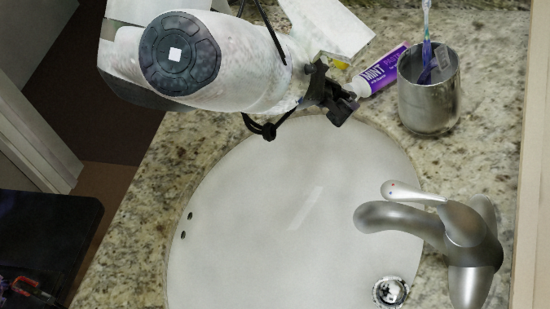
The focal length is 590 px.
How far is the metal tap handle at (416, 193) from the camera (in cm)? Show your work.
Real size ≈ 7.2 cm
Endpoints: (380, 188), (447, 199)
Apparent size = √((447 - 380)² + (199 - 188)²) = 68 px
Depth = focal length × real size / apparent size = 590 × 7.2 / 68 = 62.5 cm
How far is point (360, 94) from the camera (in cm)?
86.3
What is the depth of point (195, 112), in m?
0.942
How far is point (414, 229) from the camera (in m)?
0.676
